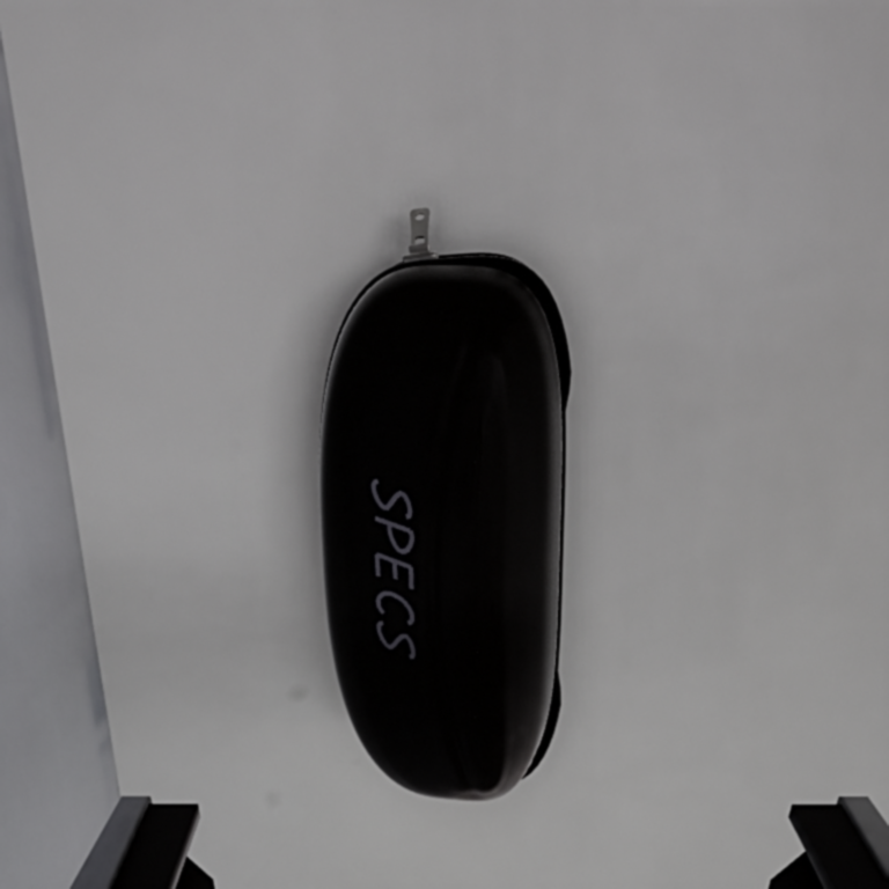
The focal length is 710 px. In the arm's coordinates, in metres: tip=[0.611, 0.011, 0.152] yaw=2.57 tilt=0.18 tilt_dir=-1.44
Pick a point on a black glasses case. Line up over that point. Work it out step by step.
Black glasses case: pixel (487, 387)
Spot straight below the gripper: (500, 594)
Offset right in the image ≈ -0.004 m
Offset up in the image ≈ 0.056 m
Image right, in the arm's axes = (cos(yaw), sin(yaw)) = (cos(2.57), sin(2.57)) = (-0.841, 0.541)
Image up, in the arm's axes = (-sin(yaw), cos(yaw)) = (-0.541, -0.841)
Move = offset right × image right + offset up × image up = -0.004 × (-0.841, 0.541) + 0.056 × (-0.541, -0.841) = (-0.027, -0.049) m
New position = tip + move = (0.611, 0.011) + (-0.027, -0.049) = (0.584, -0.038) m
Distance to move = √((-0.027)² + (-0.049)²) = 0.056 m
Lined up before the move (within 0.02 m)? 0.056 ≥ 0.02, so no
